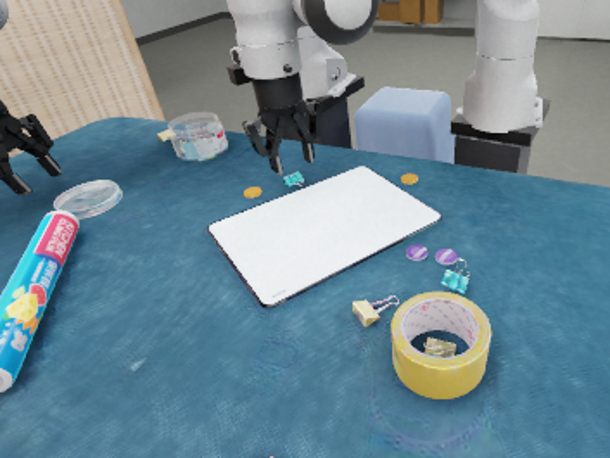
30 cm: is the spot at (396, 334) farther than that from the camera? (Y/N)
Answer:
Y.
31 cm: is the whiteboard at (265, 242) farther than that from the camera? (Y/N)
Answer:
Y.
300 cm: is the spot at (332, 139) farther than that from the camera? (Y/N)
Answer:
N.
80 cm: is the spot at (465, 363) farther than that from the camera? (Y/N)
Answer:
N.
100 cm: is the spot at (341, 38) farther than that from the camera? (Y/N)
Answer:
N.
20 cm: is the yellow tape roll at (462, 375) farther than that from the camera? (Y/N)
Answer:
Y.
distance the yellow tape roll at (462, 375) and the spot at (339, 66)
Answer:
Estimated: 92.8 cm.
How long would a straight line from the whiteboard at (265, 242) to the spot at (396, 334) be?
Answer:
Close to 29.4 cm.
